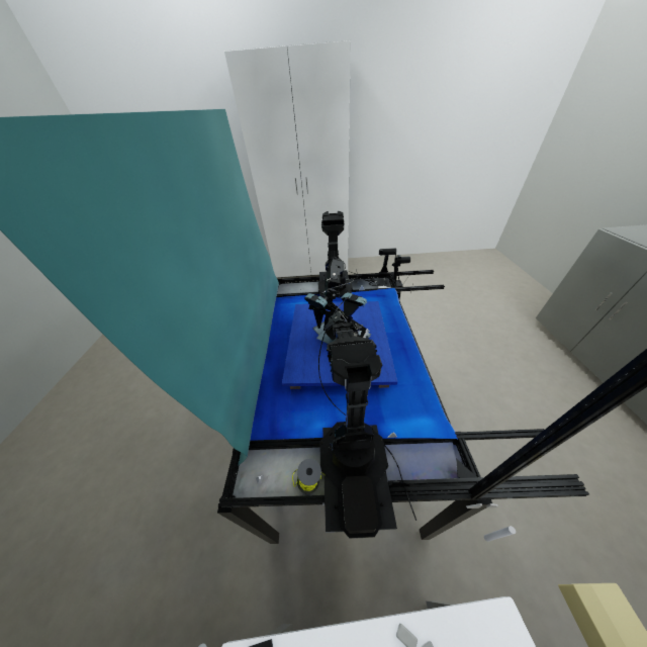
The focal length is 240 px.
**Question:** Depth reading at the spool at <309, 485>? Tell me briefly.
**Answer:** Close to 64.8 centimeters.

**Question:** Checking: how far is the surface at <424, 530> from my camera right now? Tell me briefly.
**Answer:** 110.9 centimeters from the camera.

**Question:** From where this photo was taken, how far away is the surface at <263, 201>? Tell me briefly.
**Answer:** Estimated at 236.5 centimeters.

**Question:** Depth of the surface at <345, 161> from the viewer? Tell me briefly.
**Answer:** Estimated at 216.2 centimeters.

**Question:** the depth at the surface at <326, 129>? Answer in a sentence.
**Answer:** That's 201.0 centimeters.

